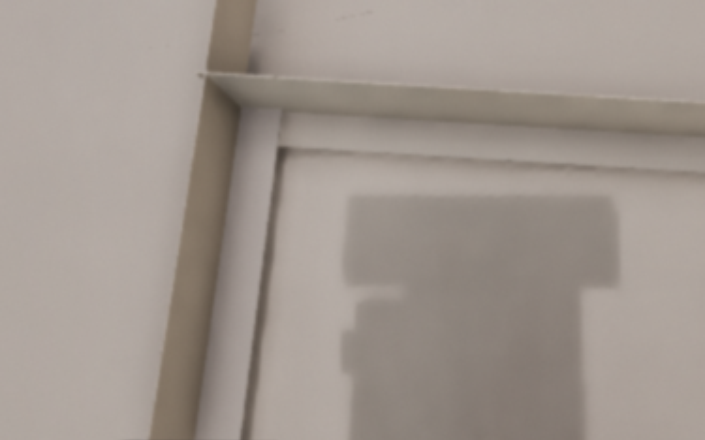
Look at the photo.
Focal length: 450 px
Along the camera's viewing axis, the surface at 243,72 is one hundred eighty-two millimetres out.
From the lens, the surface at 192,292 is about one hundred fifty-seven millimetres away.
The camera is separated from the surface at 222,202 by one hundred seventy-two millimetres.
